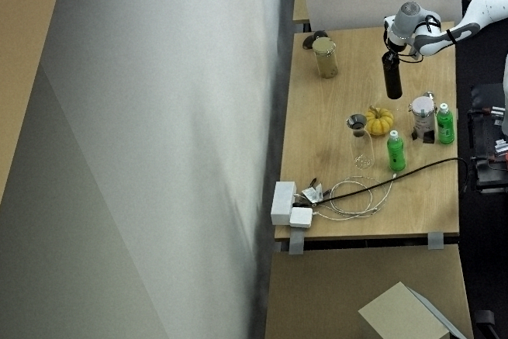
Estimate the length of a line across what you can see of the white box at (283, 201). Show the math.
Real size ≈ 18.6 cm
Endpoints: (279, 224), (287, 181)
Size in the image = √((287 - 279)² + (224 - 181)²) = 44 px
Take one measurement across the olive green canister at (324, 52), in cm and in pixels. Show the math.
Real size ≈ 18.9 cm
Endpoints: (322, 37), (328, 79)
Size in the image = √((328 - 322)² + (79 - 37)²) = 42 px
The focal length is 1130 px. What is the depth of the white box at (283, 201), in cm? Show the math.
Distance = focal length × real size / size in the image = 1130 × 18.6 / 44 = 477.7 cm
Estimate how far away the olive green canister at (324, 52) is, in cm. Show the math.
Distance = focal length × real size / size in the image = 1130 × 18.9 / 42 = 508.5 cm
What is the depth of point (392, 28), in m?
4.314
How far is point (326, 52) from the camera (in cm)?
484.4
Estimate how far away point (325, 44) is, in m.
4.859
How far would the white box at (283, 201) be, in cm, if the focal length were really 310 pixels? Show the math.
Distance = focal length × real size / size in the image = 310 × 18.6 / 44 = 131.0 cm
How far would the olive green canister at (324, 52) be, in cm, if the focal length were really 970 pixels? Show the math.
Distance = focal length × real size / size in the image = 970 × 18.9 / 42 = 436.5 cm
